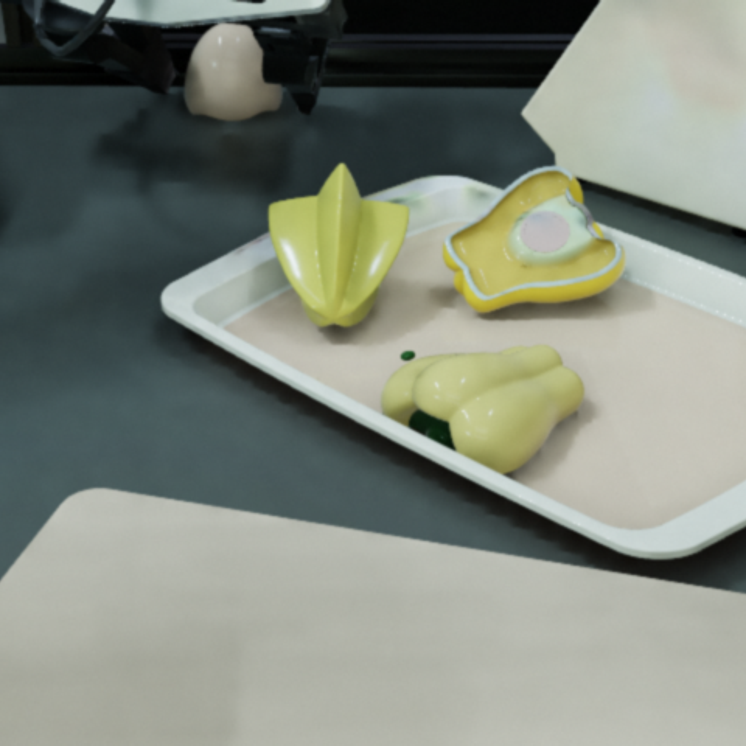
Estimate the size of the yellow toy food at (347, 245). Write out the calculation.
Physical size ≈ 4.1 cm
Endpoints: (318, 194), (377, 295)
Apparent size = √((377 − 318)² + (295 − 194)²) = 117 px
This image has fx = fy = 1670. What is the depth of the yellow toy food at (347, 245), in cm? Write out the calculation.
Distance = focal length × physical size ÷ apparent size = 1670 × 4.1 ÷ 117 = 58.5 cm
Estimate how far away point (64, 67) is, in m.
0.78
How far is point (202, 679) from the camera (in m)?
0.25
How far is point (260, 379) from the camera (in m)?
0.54
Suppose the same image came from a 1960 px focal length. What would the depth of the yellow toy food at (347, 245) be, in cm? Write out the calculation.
Distance = focal length × physical size ÷ apparent size = 1960 × 4.1 ÷ 117 = 68.7 cm
